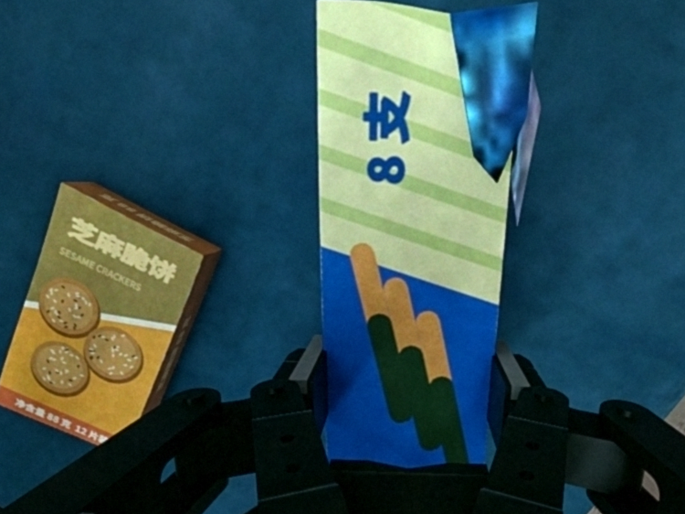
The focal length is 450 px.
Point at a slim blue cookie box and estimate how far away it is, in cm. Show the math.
Position in the image: (433, 146)
Edges: (319, 233), (505, 231)
Size in the image = √((505 - 319)² + (233 - 231)²) = 186 px
True size ≈ 5.3 cm
Depth = focal length · true size / size in the image = 450 · 5.3 / 186 = 12.8 cm
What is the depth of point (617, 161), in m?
0.258
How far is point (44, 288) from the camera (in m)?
0.257
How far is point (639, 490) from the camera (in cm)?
10.6
